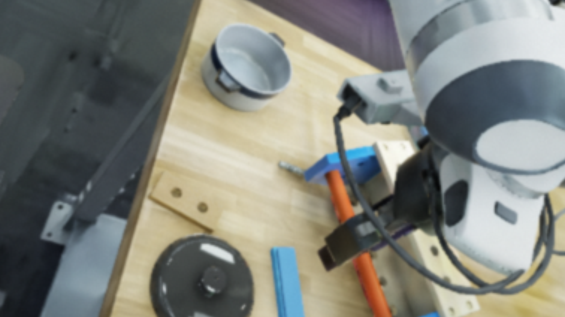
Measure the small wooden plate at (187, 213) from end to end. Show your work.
True span ≈ 8.7 cm
Edges: (155, 183), (218, 219)
Span in pixels = √((218 − 155)² + (219 − 183)²) = 73 px
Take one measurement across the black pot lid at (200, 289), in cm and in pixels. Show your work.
True span ≈ 11.8 cm
Edges: (149, 289), (254, 289)
Span in pixels = 254 − 149 = 105 px
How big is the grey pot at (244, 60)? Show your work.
True span ≈ 12.9 cm
Edges: (216, 36), (276, 96)
Span in pixels = √((276 − 216)² + (96 − 36)²) = 85 px
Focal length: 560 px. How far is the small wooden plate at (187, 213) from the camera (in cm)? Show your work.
Depth = focal length × true span / span in pixels = 560 × 8.7 / 73 = 66.7 cm
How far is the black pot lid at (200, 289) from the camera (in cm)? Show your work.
Depth = focal length × true span / span in pixels = 560 × 11.8 / 105 = 62.9 cm
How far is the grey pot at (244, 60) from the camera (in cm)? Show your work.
Depth = focal length × true span / span in pixels = 560 × 12.9 / 85 = 85.0 cm
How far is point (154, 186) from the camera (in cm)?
66.7
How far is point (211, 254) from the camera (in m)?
0.65
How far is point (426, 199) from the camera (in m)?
0.44
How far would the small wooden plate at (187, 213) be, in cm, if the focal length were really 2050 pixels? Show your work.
Depth = focal length × true span / span in pixels = 2050 × 8.7 / 73 = 244.3 cm
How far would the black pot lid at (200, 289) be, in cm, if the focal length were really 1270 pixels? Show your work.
Depth = focal length × true span / span in pixels = 1270 × 11.8 / 105 = 142.7 cm
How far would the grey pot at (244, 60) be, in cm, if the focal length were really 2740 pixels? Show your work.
Depth = focal length × true span / span in pixels = 2740 × 12.9 / 85 = 415.8 cm
